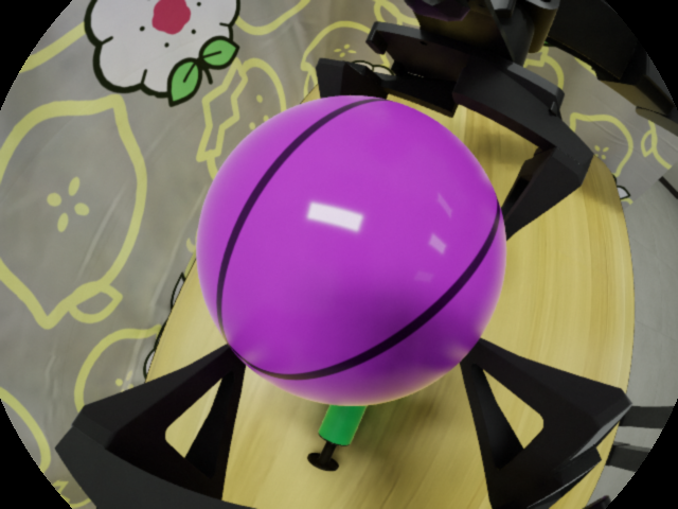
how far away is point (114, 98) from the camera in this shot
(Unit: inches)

5.2 in

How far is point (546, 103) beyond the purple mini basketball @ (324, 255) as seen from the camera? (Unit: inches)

0.8 in

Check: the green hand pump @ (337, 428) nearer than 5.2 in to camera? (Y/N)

N

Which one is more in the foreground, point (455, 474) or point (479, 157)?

Point (455, 474)

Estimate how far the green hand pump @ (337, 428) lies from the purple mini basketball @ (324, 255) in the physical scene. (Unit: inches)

7.2 in

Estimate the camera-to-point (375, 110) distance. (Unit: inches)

2.4 in

